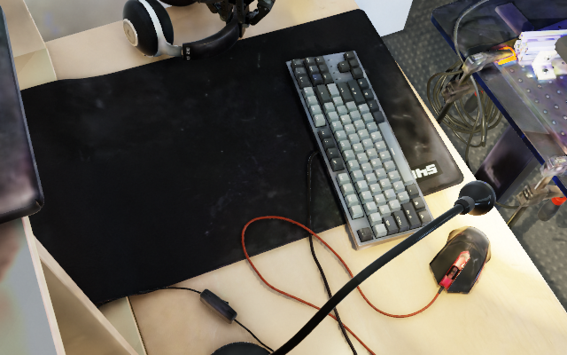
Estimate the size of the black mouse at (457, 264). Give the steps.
True span ≈ 11.6 cm
Endpoints: (439, 293), (480, 230)
Span in the image = sqrt((480 - 439)^2 + (293 - 230)^2) = 75 px
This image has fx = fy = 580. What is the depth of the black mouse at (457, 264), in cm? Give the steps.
Distance = focal length * true span / span in the image = 580 * 11.6 / 75 = 89.7 cm
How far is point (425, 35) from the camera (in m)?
2.114
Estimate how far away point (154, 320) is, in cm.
81.9
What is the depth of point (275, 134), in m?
0.973
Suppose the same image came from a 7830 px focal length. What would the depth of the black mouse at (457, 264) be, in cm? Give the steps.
Distance = focal length * true span / span in the image = 7830 * 11.6 / 75 = 1211.0 cm
